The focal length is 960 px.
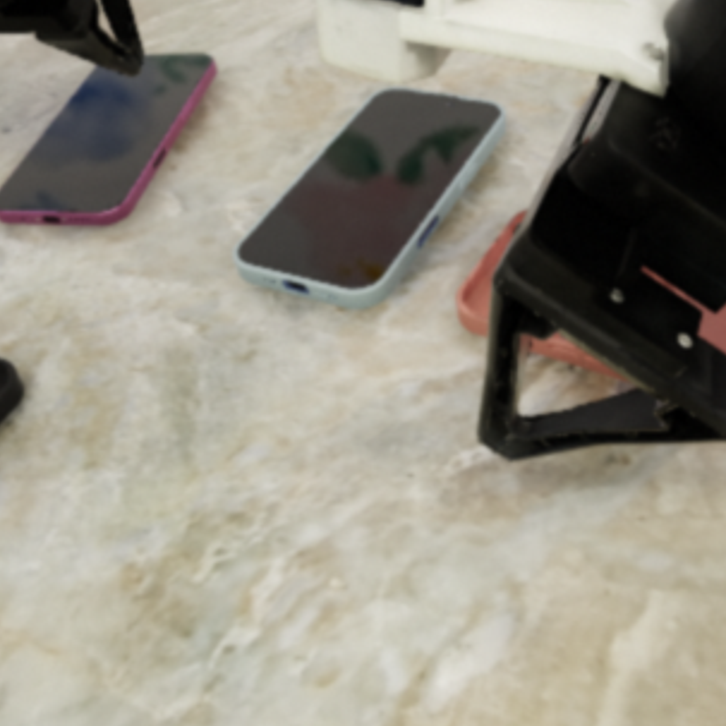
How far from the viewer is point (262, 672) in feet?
0.93

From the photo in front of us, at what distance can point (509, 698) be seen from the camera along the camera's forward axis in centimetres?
26.6

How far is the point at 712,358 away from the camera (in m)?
0.21

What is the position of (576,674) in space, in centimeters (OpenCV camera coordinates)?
(6.1, 8.8, 26.7)

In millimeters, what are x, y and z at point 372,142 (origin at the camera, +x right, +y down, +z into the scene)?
(5, -105, 458)

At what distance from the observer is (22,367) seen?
396 mm

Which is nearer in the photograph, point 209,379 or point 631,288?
point 631,288

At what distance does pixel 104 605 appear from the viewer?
12.14 inches

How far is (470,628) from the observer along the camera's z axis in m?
0.28

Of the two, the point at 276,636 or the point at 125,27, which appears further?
the point at 125,27

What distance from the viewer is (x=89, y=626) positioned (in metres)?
0.30

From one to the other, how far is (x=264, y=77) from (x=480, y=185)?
16.9 centimetres

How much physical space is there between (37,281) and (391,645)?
0.25 metres

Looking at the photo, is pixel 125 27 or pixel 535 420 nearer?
pixel 535 420

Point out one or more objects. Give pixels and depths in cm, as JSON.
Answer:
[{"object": "light blue phone case", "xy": [315, 291], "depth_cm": 39.4}]

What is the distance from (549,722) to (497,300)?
4.93 inches

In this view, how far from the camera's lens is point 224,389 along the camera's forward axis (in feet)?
1.22
